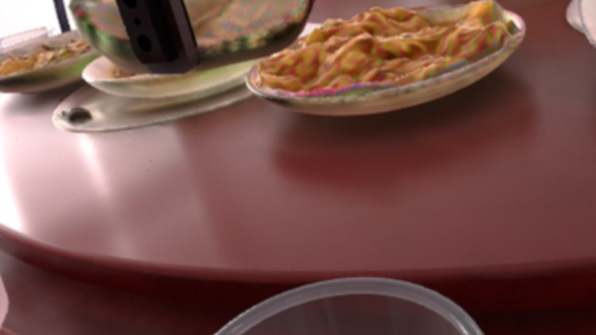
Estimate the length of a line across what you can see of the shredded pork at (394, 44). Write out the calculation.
Real size ≈ 17.0 cm
Edge pixels: (257, 73), (513, 21)
Apparent size = √((513 − 257)² + (73 − 21)²) = 261 px
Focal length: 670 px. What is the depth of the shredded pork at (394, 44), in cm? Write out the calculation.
Distance = focal length × real size ÷ apparent size = 670 × 17.0 ÷ 261 = 43.6 cm
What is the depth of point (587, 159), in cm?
29.2
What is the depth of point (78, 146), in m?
0.502
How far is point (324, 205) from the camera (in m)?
0.314
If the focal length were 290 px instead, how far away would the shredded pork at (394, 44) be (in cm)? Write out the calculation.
Distance = focal length × real size ÷ apparent size = 290 × 17.0 ÷ 261 = 18.9 cm
